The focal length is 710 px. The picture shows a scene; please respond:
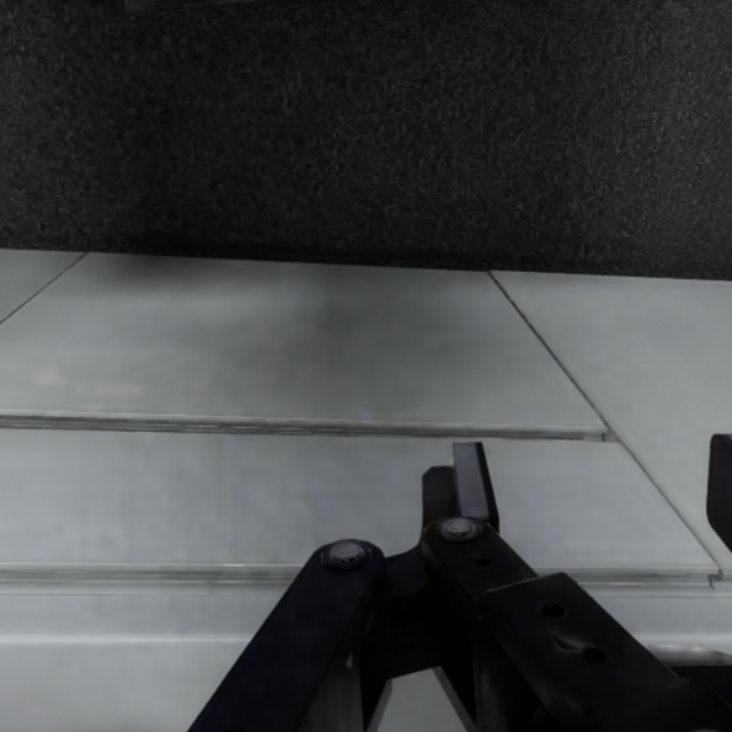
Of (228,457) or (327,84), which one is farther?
(327,84)

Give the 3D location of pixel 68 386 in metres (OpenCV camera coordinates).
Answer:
(-0.264, 0.018, 0.636)

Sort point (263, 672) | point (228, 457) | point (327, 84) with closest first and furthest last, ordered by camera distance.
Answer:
point (263, 672)
point (228, 457)
point (327, 84)

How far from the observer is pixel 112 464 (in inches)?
20.67

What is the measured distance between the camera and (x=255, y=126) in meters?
1.118

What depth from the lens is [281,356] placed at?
28.79 inches

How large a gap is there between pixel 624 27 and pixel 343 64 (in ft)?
1.468

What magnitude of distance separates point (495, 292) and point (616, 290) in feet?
0.621

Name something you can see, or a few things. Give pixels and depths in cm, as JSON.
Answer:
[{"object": "cabinet door", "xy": [479, 374], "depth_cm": 72.0}]

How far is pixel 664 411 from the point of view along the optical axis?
666 millimetres

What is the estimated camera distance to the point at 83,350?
71.3 centimetres

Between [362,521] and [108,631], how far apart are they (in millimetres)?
171

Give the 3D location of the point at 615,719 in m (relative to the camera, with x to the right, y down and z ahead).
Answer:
(0.023, 0.033, 0.068)

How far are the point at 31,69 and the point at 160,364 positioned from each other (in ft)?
2.180

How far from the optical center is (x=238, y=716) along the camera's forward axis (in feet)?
0.270

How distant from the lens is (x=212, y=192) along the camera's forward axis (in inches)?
45.53

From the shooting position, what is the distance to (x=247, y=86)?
3.589ft

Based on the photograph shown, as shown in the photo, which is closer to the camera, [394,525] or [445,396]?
[394,525]
